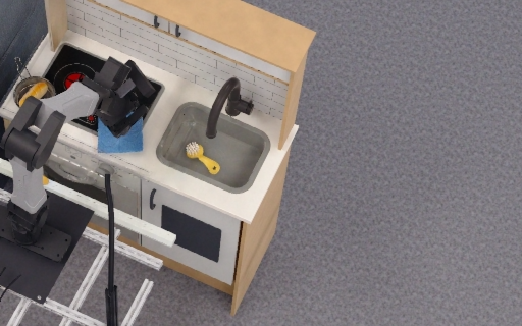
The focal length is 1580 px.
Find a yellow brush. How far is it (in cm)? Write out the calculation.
Pixel: (196, 148)
Edge pixels: (186, 145), (219, 169)
Size in the image = sqrt((219 - 186)**2 + (169 - 145)**2) = 41 px
True size ~ 9.7 cm
Depth = focal length * true size / size in the image = 1580 * 9.7 / 41 = 373.8 cm
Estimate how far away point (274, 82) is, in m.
3.648
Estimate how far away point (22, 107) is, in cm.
324.8
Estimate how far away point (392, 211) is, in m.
4.409
